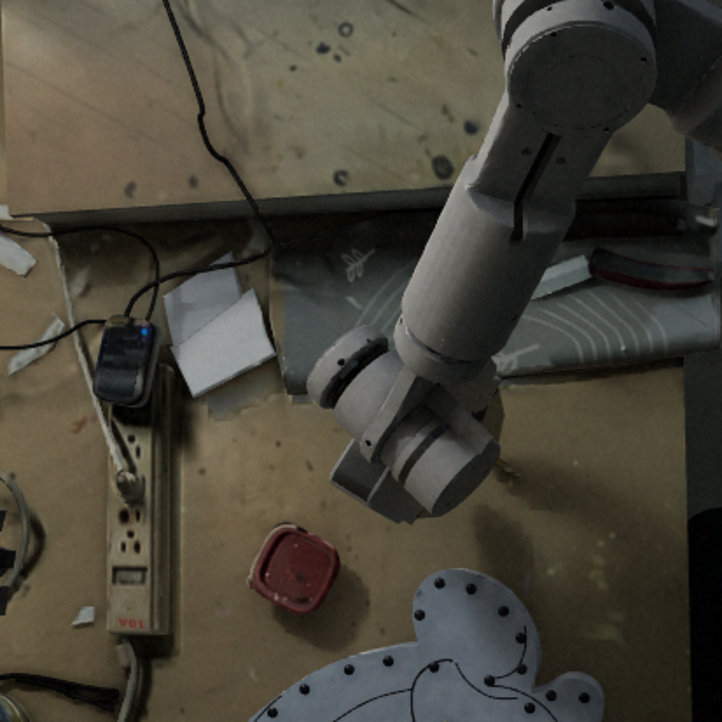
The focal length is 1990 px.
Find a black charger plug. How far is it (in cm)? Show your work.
Position in the image: (119, 364)
Endpoints: (118, 403), (135, 318)
Apparent size = √((135 - 118)² + (403 - 318)²) = 87 px
Actual size ≈ 8.0 cm
Distance = focal length × actual size / apparent size = 1990 × 8.0 / 87 = 183.0 cm
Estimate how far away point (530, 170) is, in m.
1.173
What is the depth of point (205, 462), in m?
1.885
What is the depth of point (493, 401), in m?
1.694
